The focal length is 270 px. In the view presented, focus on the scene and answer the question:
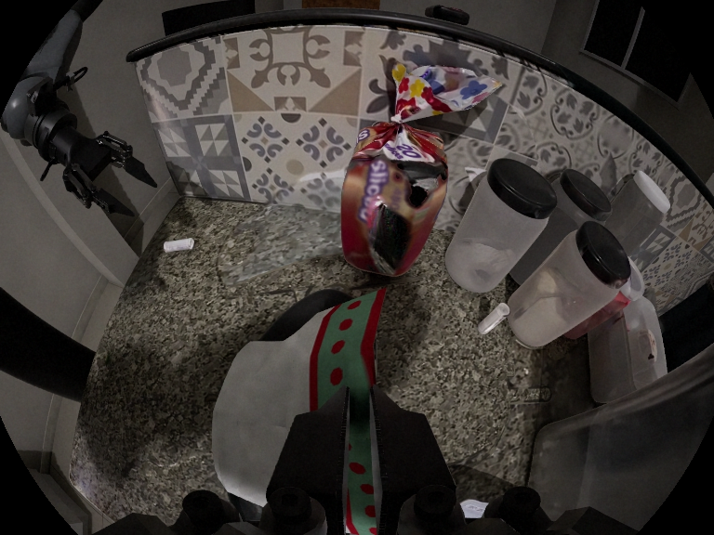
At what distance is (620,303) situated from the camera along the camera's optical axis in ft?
0.727

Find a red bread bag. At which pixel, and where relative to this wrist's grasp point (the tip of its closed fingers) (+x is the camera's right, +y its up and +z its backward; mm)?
[377, 190], offset (19, 120, -153)

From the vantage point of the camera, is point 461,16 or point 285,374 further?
point 461,16

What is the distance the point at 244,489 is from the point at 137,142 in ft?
6.084

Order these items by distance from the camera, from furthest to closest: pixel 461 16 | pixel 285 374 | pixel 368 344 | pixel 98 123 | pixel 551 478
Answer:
pixel 98 123
pixel 461 16
pixel 551 478
pixel 285 374
pixel 368 344

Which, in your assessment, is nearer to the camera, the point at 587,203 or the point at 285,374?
the point at 285,374

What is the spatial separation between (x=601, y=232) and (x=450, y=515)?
32.8 cm

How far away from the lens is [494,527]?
0.057 ft

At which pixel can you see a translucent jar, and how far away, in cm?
[487, 262], 30.1 cm

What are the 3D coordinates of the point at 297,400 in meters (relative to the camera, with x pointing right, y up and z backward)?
(-0.032, -0.070, -0.126)

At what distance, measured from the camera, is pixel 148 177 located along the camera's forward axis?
254 millimetres

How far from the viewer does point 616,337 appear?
245mm

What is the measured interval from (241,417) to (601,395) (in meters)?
0.457

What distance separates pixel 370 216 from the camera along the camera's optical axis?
272 mm

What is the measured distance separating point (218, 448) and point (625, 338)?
493 mm

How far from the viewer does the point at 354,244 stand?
0.331 m

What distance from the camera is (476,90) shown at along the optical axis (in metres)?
0.220

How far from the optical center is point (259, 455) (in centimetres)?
13.1

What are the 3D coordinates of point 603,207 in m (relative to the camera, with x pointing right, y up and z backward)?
(0.308, 0.075, -0.225)
